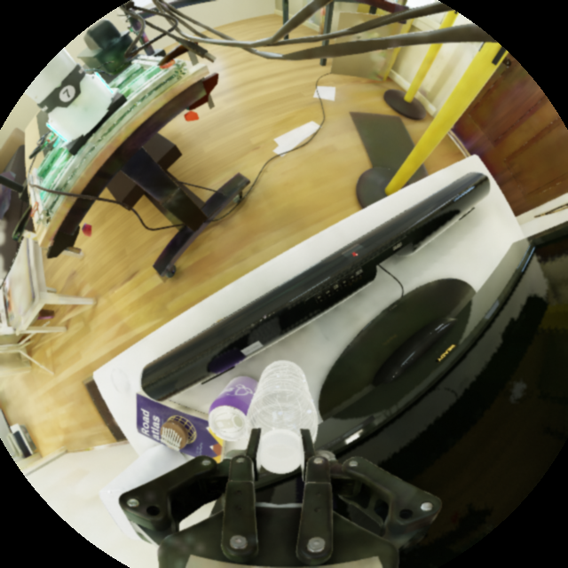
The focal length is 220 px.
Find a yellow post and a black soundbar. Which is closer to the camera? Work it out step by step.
Yellow post: at (373, 181), depth ~ 103.5 cm
Black soundbar: at (448, 203), depth ~ 30.2 cm
Comparison: 30.2 < 103.5
Closer to the camera: black soundbar
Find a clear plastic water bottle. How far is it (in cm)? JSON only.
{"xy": [283, 388], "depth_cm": 18.1}
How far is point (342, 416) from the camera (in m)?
0.29
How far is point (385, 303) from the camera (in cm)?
37.0
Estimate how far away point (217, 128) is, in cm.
114.8
